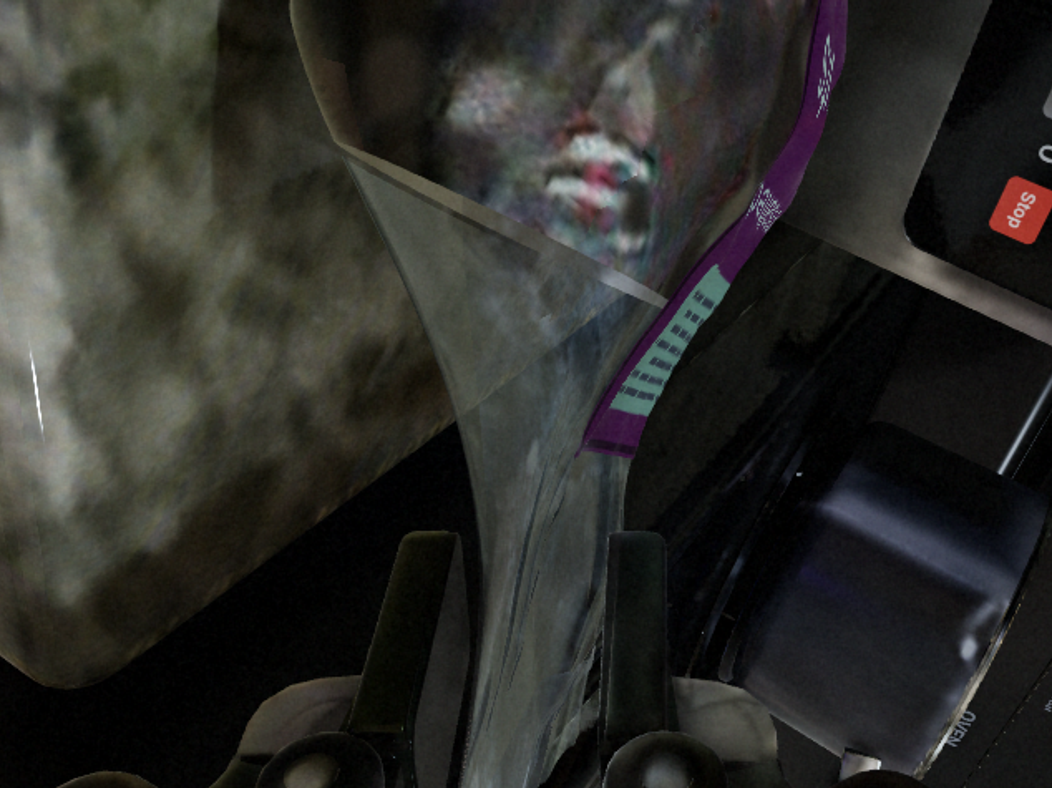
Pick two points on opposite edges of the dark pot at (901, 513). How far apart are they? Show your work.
Physical size ≈ 14.0 cm
Edge pixels: (818, 744), (962, 456)
Size in pixels = sqrt((962 - 818)^2 + (744 - 456)^2) = 322 px
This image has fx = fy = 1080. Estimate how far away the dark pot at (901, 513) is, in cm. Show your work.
Depth = focal length * physical size / size in pixels = 1080 * 14.0 / 322 = 47.0 cm
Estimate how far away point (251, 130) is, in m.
0.17
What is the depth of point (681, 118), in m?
0.12
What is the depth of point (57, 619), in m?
0.19
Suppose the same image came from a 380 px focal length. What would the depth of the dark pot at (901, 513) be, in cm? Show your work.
Depth = focal length * physical size / size in pixels = 380 * 14.0 / 322 = 16.5 cm
